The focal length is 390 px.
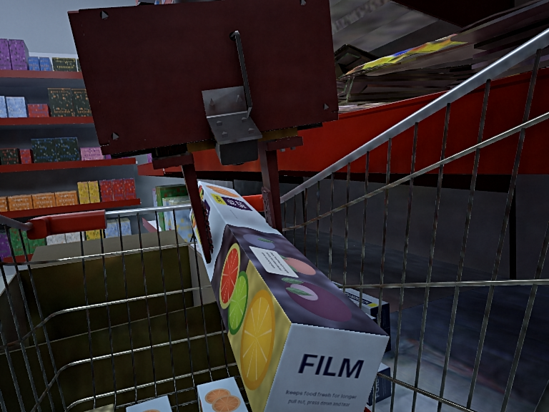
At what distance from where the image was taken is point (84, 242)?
1.250 m

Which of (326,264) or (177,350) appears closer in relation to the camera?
(177,350)

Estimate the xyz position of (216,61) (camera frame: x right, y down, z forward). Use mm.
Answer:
(-37, -91, 246)

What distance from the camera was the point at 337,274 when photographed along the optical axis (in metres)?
1.043

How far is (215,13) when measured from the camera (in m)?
0.240

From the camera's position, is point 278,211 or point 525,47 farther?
point 278,211

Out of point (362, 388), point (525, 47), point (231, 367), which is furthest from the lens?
point (231, 367)

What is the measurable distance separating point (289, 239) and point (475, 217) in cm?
72.7

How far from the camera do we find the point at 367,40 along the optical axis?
114.7 cm

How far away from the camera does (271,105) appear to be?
0.859ft

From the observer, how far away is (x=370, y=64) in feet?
1.409

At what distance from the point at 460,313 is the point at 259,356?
0.698 meters

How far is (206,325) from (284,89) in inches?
17.54

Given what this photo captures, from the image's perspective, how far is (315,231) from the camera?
1.689 metres

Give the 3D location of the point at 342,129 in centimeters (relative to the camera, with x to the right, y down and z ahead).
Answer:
(7.4, -8.3, 41.8)

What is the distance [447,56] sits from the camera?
394 mm

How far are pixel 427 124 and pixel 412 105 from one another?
0.023m
